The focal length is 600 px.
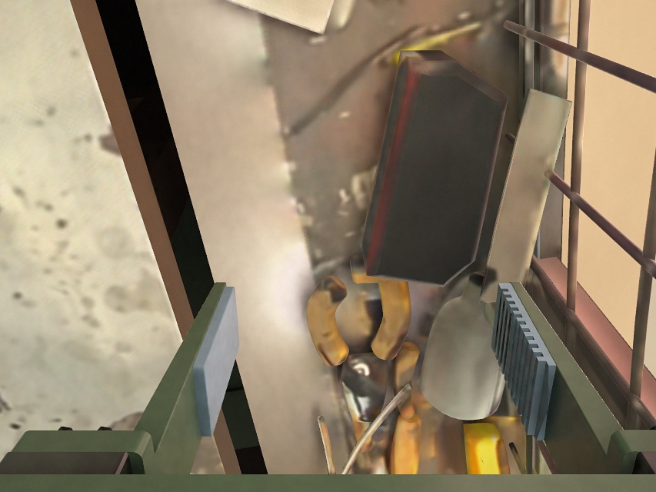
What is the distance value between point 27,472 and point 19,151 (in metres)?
0.131

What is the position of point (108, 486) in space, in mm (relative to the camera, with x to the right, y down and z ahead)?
(-38, 41, 104)

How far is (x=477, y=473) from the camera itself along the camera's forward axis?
0.357m

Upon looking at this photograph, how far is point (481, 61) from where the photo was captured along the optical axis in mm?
267

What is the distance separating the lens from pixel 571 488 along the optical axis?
0.332 feet

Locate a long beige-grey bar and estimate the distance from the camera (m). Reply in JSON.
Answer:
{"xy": [553, 119], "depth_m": 0.230}

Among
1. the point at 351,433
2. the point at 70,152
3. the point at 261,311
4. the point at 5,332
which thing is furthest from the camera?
the point at 351,433

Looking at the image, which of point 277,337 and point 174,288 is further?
point 277,337

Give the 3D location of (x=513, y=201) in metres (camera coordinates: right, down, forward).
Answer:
(0.078, -0.019, 0.251)

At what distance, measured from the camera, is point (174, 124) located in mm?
273

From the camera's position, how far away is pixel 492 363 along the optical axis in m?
0.292

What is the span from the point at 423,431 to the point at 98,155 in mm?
257

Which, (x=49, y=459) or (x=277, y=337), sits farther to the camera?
(x=277, y=337)

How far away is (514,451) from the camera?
371mm

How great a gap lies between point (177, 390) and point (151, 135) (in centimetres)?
40.7

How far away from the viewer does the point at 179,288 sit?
0.876ft

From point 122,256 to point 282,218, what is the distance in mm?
90

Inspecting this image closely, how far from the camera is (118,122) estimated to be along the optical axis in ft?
0.726
